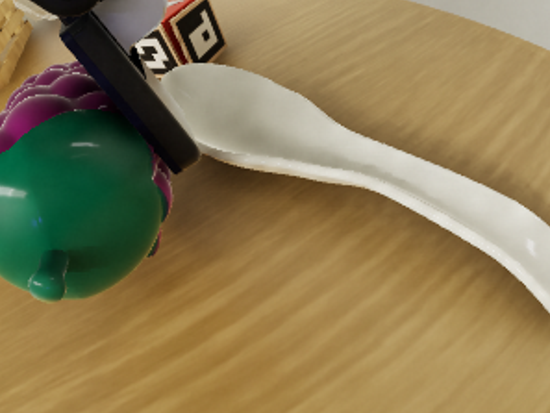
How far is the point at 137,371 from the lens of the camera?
87mm

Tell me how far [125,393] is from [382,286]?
6.3 cm

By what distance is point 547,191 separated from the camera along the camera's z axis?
9.5cm

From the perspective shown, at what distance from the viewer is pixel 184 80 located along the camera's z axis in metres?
0.135

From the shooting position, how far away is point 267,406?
7.7 cm

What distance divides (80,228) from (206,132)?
0.238 ft

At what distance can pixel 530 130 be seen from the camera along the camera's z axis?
109 mm

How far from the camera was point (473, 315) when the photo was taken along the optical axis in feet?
0.264

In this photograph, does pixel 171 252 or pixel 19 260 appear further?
pixel 171 252

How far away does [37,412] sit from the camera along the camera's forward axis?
8.1 cm

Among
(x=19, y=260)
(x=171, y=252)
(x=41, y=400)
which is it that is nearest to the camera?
(x=19, y=260)

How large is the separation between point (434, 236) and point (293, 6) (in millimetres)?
160

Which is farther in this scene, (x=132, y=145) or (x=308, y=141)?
(x=308, y=141)

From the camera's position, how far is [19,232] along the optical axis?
59 millimetres

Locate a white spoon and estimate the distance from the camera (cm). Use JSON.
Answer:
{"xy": [258, 139], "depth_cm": 12.9}

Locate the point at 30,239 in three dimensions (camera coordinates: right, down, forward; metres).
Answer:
(-0.040, 0.006, 0.060)

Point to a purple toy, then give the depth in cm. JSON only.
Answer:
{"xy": [54, 180], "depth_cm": 5.9}

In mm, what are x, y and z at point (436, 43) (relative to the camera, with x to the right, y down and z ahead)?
(68, -62, 150)
